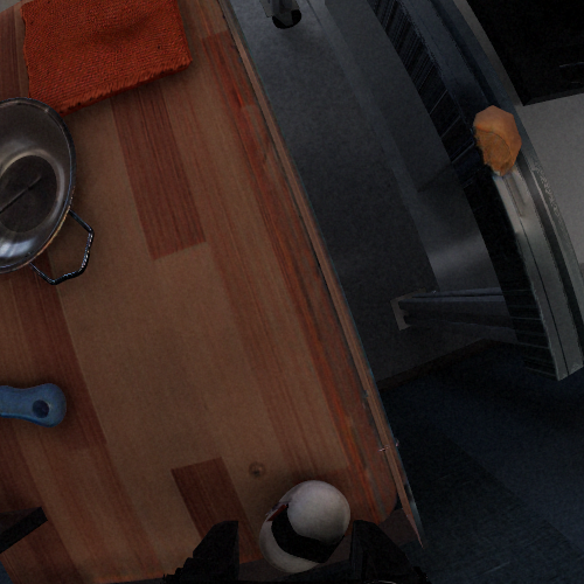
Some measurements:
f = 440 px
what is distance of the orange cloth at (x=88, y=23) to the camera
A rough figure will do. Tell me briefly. Close to 21 centimetres.
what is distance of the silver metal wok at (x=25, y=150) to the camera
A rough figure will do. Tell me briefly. Close to 22 centimetres.
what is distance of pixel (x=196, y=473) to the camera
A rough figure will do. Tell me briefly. Close to 22 centimetres.
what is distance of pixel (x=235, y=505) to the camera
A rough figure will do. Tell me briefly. Close to 22 centimetres.
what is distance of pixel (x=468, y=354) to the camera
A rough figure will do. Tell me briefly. Close to 72 centimetres.
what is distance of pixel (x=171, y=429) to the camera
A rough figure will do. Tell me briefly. Close to 22 centimetres.
